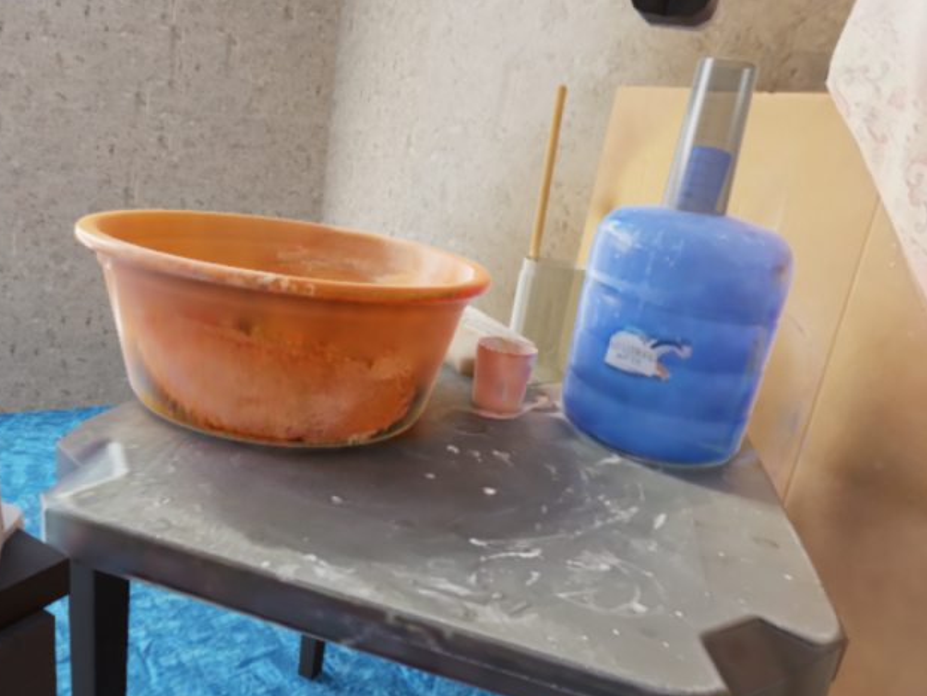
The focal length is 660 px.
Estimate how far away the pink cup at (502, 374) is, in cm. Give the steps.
True size: about 7.1 cm
Opposite edges: (475, 370), (528, 379)
Size in the image = sqrt((528 - 475)^2 + (379 - 370)^2) = 54 px
Distance = focal length * true size / size in the image = 660 * 7.1 / 54 = 86.8 cm
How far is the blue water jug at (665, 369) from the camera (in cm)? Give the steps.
True size: about 28.9 cm
Opposite edges: (643, 458), (704, 214)
Size in the image = sqrt((704 - 643)^2 + (458 - 214)^2) = 252 px
Distance = focal length * true size / size in the image = 660 * 28.9 / 252 = 75.7 cm
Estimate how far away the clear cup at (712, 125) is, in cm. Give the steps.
True size: about 16.7 cm
Opposite edges: (693, 212), (727, 58)
Size in the image = sqrt((727 - 693)^2 + (212 - 58)^2) = 158 px
Distance = focal length * true size / size in the image = 660 * 16.7 / 158 = 69.8 cm
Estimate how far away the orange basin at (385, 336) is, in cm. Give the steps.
True size: about 33.9 cm
Opposite edges: (113, 311), (446, 353)
Size in the image = sqrt((446 - 113)^2 + (353 - 311)^2) = 336 px
Distance = focal length * true size / size in the image = 660 * 33.9 / 336 = 66.6 cm
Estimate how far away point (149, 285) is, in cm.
60.8
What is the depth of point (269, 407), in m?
0.642
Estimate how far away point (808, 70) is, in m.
1.008
